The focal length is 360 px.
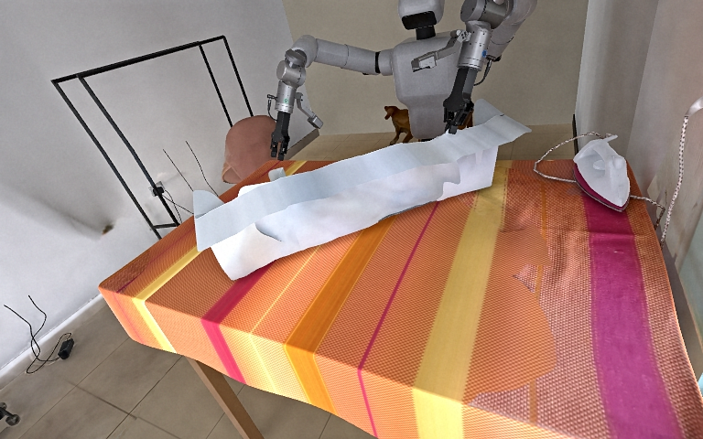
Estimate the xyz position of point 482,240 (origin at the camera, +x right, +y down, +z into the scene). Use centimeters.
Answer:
(30.7, 5.0, 83.5)

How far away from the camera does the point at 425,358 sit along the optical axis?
609mm

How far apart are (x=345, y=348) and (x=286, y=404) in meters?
1.211

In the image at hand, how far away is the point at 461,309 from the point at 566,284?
203 millimetres

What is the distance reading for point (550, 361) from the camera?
0.558 m

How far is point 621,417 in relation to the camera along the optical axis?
18.66 inches

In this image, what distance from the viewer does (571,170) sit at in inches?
39.81

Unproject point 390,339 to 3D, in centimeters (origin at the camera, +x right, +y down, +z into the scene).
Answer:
(7.1, 22.1, 65.5)

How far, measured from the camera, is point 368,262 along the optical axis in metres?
0.854

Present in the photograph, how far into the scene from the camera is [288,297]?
2.655ft

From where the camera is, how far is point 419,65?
75.7cm

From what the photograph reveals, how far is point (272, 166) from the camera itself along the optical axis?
153.1cm

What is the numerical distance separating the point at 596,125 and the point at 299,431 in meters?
2.216

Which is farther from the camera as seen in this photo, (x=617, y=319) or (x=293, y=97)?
(x=293, y=97)

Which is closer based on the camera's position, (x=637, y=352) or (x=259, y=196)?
(x=637, y=352)

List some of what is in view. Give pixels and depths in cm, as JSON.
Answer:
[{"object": "large pale fabric", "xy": [309, 218], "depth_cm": 88.3}, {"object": "white iron cord", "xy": [681, 150], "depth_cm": 62.9}]

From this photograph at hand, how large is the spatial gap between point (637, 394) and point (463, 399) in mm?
233

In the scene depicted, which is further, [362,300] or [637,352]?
[362,300]
